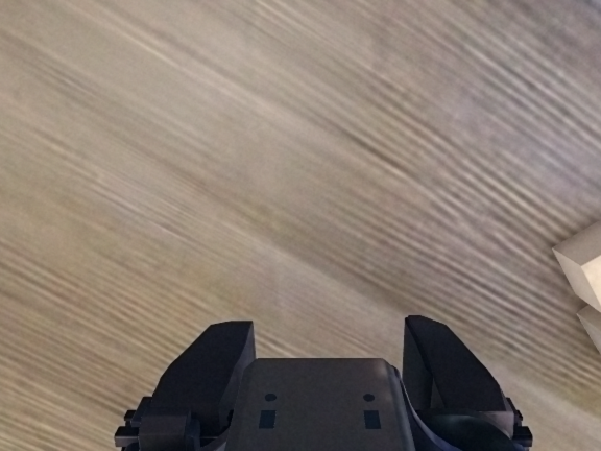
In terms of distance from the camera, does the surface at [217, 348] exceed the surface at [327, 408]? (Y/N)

Y

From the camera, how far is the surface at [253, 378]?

roughly 91 mm

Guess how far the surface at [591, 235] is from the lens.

roughly 238 mm

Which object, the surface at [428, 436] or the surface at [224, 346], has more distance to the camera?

the surface at [224, 346]

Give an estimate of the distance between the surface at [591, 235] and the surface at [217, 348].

roughly 190 mm

